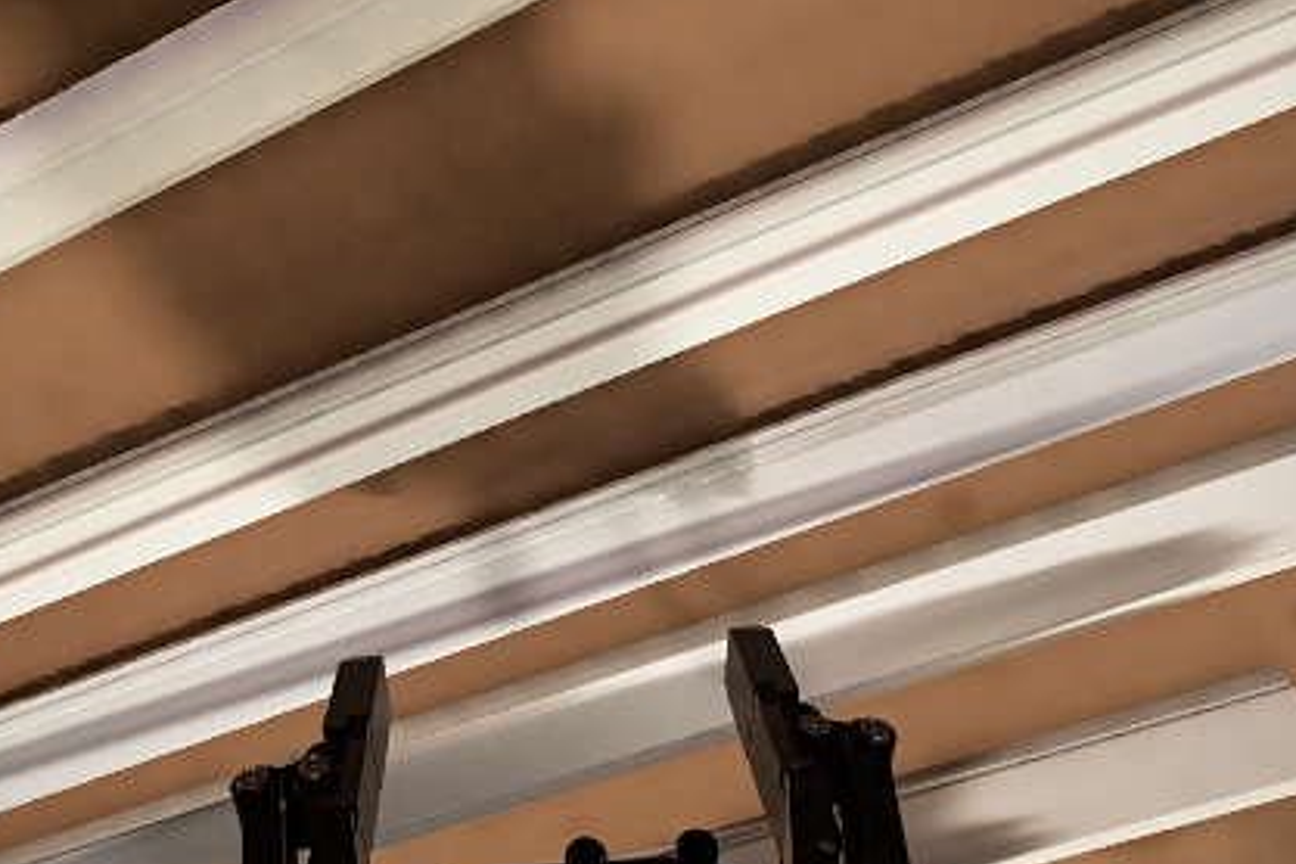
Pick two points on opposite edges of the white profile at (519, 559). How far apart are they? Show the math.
True size ~ 2.8 cm
Opposite edges: (506, 522), (541, 621)
Size in pixels = sqrt((541 - 506)**2 + (621 - 522)**2) = 105 px
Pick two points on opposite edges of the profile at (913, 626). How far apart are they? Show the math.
True size ~ 3.5 cm
Opposite edges: (892, 559), (929, 677)
Size in pixels = sqrt((929 - 892)**2 + (677 - 559)**2) = 124 px
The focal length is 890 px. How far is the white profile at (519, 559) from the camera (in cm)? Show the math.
Distance from the camera = focal length * true size / size in pixels = 890 * 2.8 / 105 = 23.7 cm
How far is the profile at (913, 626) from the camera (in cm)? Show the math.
Distance from the camera = focal length * true size / size in pixels = 890 * 3.5 / 124 = 25.1 cm
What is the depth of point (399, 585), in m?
0.239
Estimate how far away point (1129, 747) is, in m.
0.288
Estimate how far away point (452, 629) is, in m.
0.241
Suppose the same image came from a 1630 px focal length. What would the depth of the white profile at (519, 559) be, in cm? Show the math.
Distance from the camera = focal length * true size / size in pixels = 1630 * 2.8 / 105 = 43.5 cm
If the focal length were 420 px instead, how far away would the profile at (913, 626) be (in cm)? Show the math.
Distance from the camera = focal length * true size / size in pixels = 420 * 3.5 / 124 = 11.9 cm
